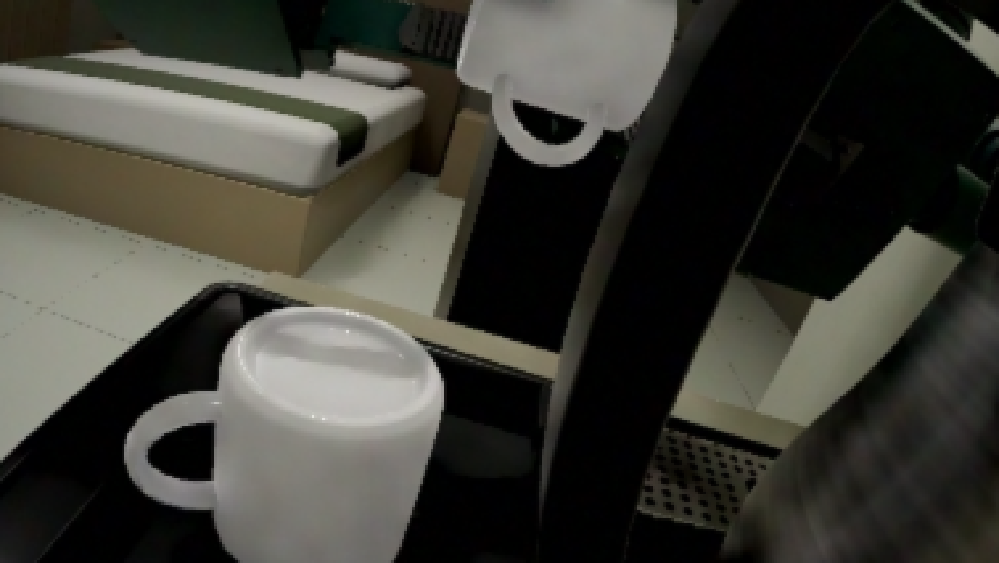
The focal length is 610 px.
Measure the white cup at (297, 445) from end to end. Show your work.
Physical span ≈ 8.6 cm
Edge pixels: (224, 545), (388, 323)
Span in pixels = √((388 - 224)² + (545 - 323)²) = 276 px
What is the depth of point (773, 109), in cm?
6.1
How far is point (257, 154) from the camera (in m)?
1.932
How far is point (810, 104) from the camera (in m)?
0.060
